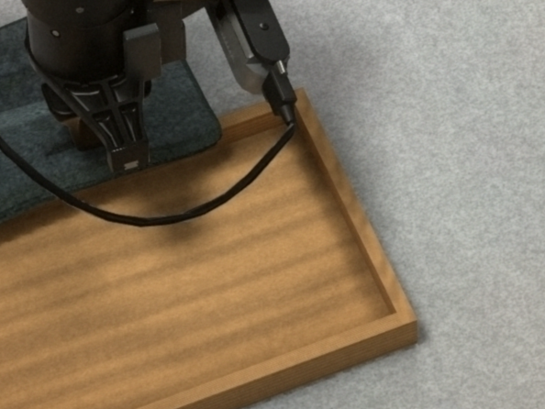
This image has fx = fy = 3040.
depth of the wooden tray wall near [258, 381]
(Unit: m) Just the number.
1.57

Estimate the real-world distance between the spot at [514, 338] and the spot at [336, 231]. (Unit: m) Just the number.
0.11

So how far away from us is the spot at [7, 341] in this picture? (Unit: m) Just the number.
1.61

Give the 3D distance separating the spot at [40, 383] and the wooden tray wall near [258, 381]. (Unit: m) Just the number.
0.12

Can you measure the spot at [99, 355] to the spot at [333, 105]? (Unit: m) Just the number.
0.20

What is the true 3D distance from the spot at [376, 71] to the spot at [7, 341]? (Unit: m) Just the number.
0.26

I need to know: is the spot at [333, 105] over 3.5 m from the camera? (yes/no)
no

